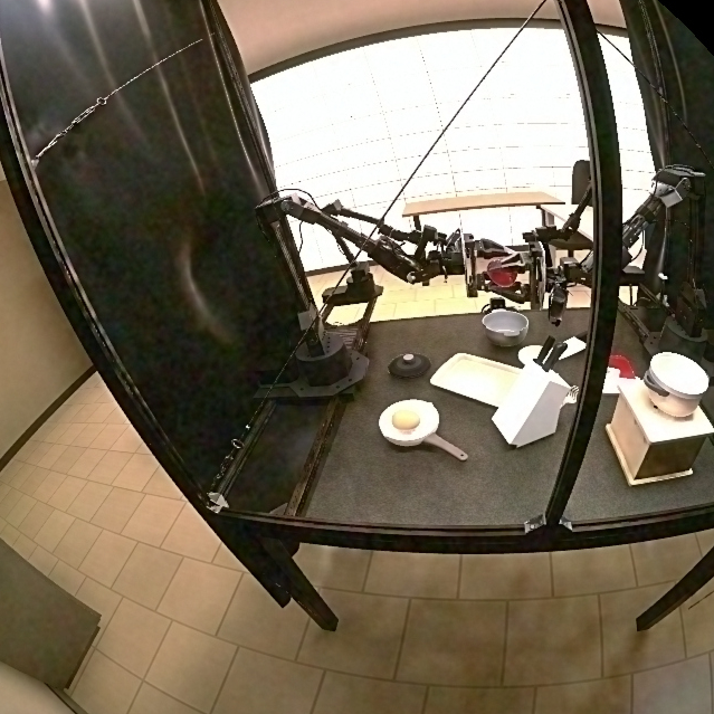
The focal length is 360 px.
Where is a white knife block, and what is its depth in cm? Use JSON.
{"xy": [531, 396], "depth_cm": 53.7}
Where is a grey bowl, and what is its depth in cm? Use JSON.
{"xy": [515, 327], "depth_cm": 86.4}
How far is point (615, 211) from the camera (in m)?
0.180
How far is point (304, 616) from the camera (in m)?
1.141
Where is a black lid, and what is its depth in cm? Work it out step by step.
Position in the image: (397, 368)
Edges: (387, 365), (431, 365)
Apparent size = 431 - 387 = 44 px
Real size ~ 11.1 cm
Depth = focal length * real size / apparent size = 360 * 11.1 / 44 = 90.8 cm
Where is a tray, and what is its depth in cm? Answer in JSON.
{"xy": [476, 384], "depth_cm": 75.0}
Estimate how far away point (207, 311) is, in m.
0.773
